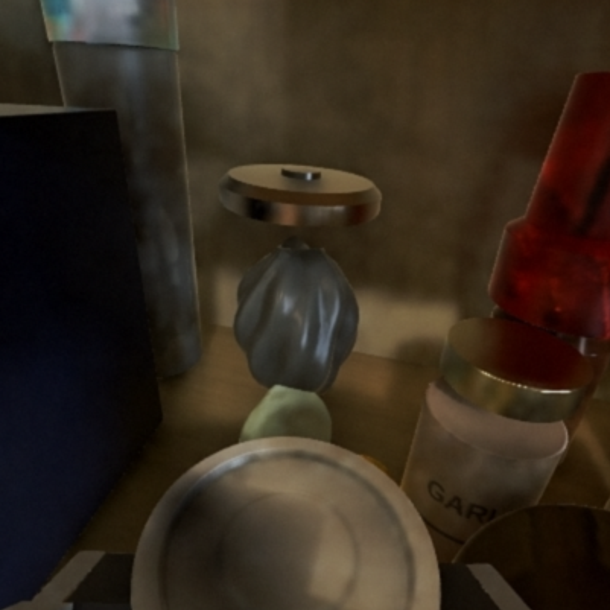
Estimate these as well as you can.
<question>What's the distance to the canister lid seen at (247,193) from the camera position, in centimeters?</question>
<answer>18.4 cm</answer>
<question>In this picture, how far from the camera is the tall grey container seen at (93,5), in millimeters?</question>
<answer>186 mm</answer>
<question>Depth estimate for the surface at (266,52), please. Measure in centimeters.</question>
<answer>25.5 cm</answer>
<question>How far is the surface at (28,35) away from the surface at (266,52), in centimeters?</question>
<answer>12.6 cm</answer>
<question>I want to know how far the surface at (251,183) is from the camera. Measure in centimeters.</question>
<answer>18.8 cm</answer>
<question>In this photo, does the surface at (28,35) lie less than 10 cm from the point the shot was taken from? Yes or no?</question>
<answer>no</answer>
